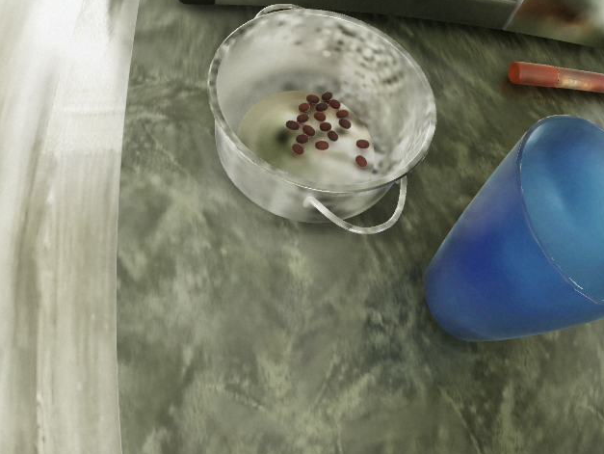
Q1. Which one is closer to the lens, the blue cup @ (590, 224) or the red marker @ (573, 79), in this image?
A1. The blue cup.

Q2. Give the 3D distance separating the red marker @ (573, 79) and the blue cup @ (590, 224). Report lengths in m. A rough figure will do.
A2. 0.20 metres.

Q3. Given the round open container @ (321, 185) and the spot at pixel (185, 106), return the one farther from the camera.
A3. The spot at pixel (185, 106).

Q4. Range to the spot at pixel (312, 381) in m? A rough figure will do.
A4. 0.24 metres.

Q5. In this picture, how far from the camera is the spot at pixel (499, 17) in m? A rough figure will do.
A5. 0.36 metres.

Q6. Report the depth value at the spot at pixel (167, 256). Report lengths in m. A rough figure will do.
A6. 0.25 metres.

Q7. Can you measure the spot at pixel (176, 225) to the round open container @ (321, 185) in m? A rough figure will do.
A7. 0.09 metres.

